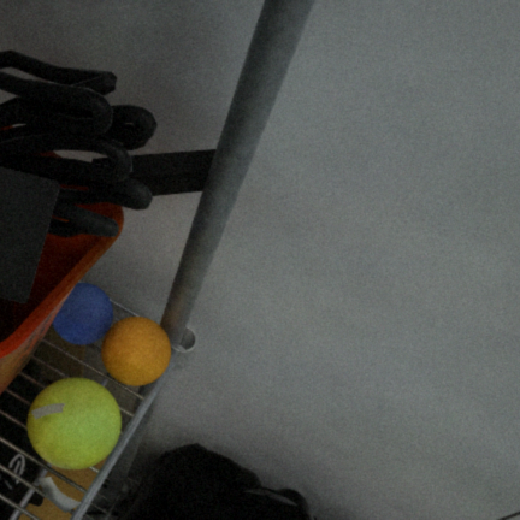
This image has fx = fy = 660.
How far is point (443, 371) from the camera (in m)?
0.628
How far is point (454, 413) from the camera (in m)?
0.670
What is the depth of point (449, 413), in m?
0.674
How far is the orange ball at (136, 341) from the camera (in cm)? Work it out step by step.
Real span ~ 6.4 cm
Endpoints: (136, 316), (136, 386)
Apparent span = 386 - 316 = 70 px
Depth = focal length * real span / apparent span = 660 * 6.4 / 70 = 60.3 cm
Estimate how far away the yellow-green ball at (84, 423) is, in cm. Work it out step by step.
Real span ~ 8.0 cm
Endpoints: (26, 423), (121, 423)
Apparent span = 121 - 26 = 95 px
Depth = focal length * real span / apparent span = 660 * 8.0 / 95 = 55.6 cm
